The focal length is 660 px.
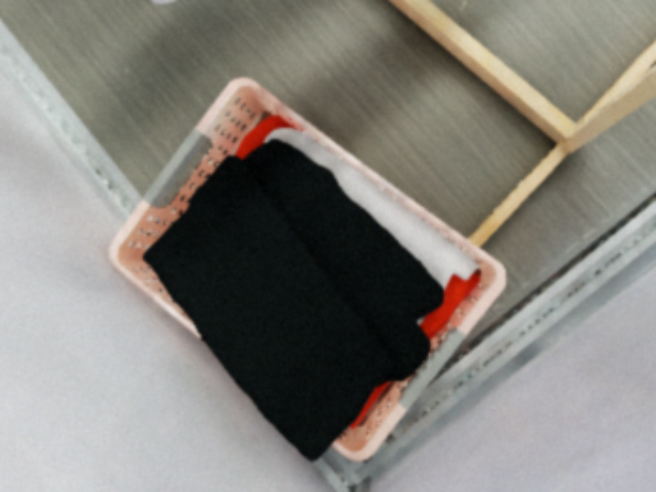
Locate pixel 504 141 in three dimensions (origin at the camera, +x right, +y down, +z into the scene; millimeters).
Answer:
(169, -100, 633)

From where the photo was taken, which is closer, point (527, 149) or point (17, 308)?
point (17, 308)

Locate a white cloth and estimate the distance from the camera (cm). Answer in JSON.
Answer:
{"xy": [421, 245], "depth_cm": 58.1}

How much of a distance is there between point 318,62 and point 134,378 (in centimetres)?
35.7

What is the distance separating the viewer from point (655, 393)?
1.336ft

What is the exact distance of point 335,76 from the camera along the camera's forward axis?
655 millimetres

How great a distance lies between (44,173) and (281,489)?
363mm

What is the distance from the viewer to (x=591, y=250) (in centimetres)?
64.3

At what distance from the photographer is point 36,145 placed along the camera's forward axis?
65.1cm

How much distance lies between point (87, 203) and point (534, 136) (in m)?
0.445

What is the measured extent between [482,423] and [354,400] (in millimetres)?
128

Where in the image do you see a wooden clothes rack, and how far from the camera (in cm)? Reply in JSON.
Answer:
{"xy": [410, 2], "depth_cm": 61.0}

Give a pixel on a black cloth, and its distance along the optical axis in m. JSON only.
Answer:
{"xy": [271, 248], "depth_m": 0.574}

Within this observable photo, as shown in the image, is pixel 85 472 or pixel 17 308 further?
pixel 17 308

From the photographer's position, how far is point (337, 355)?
22.17 inches

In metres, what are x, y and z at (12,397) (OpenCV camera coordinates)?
(-0.169, 0.081, 0.349)

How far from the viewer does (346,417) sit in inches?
22.00

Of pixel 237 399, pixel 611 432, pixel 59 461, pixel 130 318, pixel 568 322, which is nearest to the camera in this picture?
pixel 59 461

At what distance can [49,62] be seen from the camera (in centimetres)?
69.2

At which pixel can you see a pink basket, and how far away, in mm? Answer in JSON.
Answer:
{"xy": [249, 89], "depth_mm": 586}

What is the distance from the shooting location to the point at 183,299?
22.59 inches
